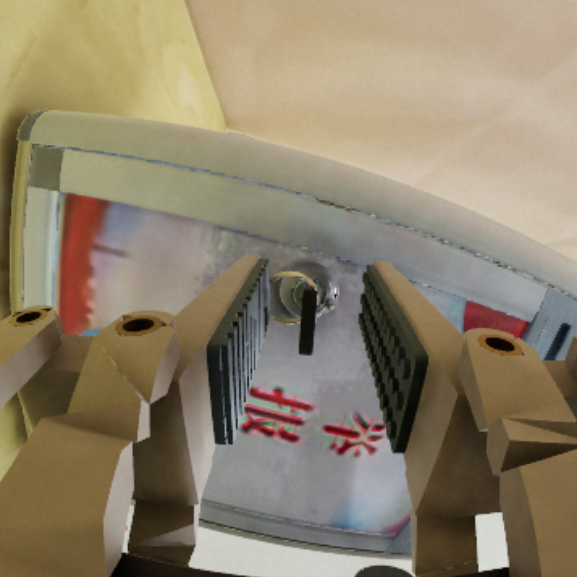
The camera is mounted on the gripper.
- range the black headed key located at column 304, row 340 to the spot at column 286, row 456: 0.08 m
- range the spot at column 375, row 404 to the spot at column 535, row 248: 0.10 m
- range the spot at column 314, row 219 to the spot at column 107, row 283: 0.09 m
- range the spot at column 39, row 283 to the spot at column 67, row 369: 0.13 m
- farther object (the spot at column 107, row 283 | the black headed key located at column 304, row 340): The spot at column 107, row 283
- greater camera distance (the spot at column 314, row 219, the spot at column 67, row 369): The spot at column 314, row 219
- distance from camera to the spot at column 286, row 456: 0.16 m
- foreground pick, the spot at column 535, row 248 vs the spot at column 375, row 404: The spot at column 535, row 248
